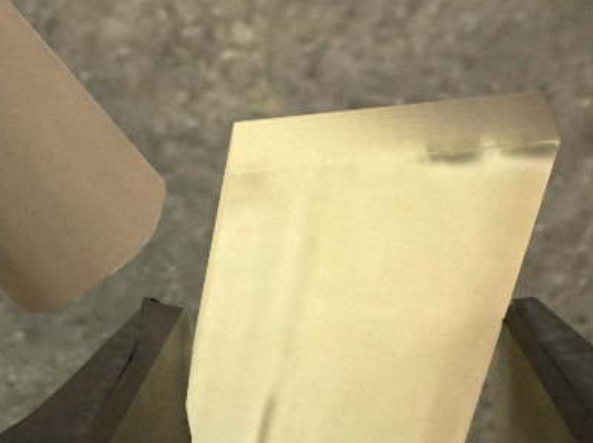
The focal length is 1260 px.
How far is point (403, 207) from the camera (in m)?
0.131
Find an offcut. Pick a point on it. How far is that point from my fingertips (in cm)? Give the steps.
Where the fingertips would meet: pixel (333, 293), depth ≈ 14.3 cm
Offcut: pixel (347, 252), depth ≈ 13.5 cm
Forward = object depth − fingertip depth = 13.5 − 14.3 = -0.8 cm
Right of the fingertips ≈ 0.1 cm
Down from the fingertips ≈ -0.5 cm
Straight-line distance = √(forward² + right² + down²) = √((-0.8)² + 0.1² + (-0.5)²) = 0.9 cm
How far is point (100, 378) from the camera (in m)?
0.119
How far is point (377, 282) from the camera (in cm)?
13.7
